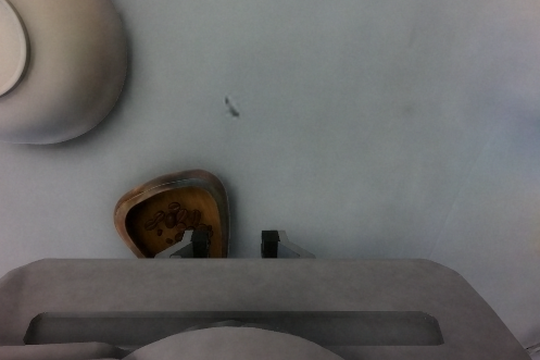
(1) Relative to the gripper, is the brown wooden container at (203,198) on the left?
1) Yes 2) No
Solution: 1
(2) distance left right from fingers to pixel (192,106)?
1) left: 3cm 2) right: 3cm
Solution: 1
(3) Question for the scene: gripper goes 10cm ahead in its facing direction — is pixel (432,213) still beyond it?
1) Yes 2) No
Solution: 2
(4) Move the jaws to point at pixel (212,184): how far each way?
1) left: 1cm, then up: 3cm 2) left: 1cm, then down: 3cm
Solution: 1
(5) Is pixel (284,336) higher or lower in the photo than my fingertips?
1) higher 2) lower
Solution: 2
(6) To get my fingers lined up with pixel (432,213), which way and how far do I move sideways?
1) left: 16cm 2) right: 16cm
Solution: 2
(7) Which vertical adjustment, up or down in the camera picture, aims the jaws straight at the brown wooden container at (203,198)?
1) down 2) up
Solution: 2
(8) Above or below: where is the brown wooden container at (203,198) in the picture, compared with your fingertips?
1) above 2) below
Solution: 1
